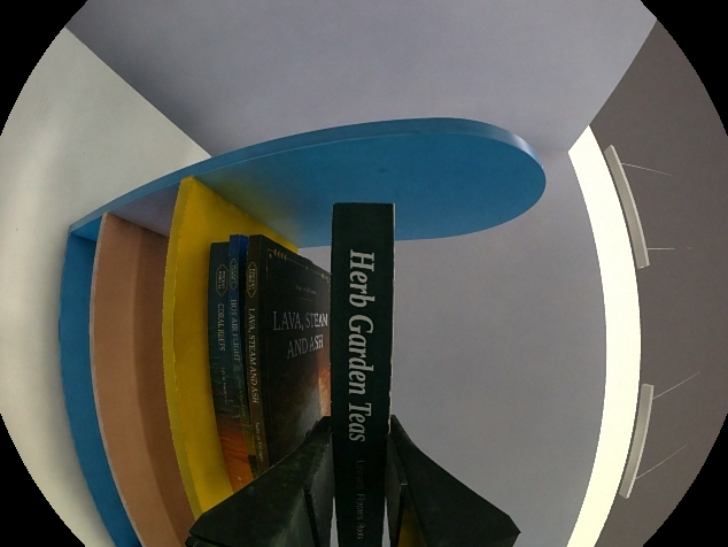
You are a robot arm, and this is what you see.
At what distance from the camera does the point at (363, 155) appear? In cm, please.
15.1 centimetres
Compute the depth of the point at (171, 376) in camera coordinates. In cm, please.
12.8 centimetres
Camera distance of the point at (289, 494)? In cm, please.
5.3 centimetres
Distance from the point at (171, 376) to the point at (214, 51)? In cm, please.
47.9 centimetres
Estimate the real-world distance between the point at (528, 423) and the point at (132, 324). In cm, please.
71.1 centimetres
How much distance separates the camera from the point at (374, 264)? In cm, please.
9.6 centimetres
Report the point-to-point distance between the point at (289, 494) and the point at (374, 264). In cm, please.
8.0 centimetres
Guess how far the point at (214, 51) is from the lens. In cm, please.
28.6 centimetres
